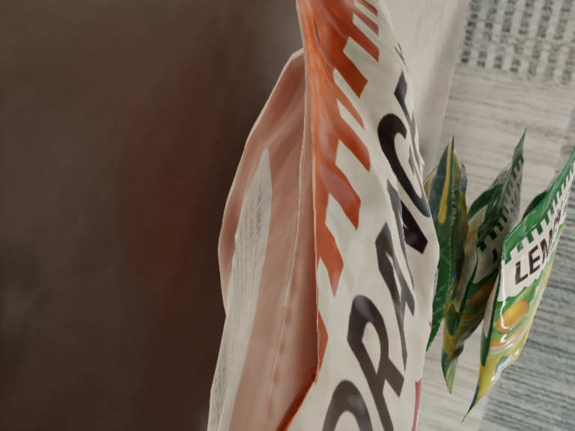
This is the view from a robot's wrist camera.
[INFO] depth to the green snack bag at (508,301): 37.1 cm
[INFO] dist the point at (207,115) to the green snack bag at (508,301): 30.3 cm
[INFO] the point at (6,352) / the point at (427,132) distance: 38.8 cm
[INFO] lens-to-point at (207,115) distance: 11.1 cm
[INFO] distance between the point at (106,16) and the point at (119,79): 0.9 cm
[INFO] closest to lens, the point at (427,132) or the point at (6,352): The point at (6,352)
[INFO] depth of the point at (82,163): 8.1 cm
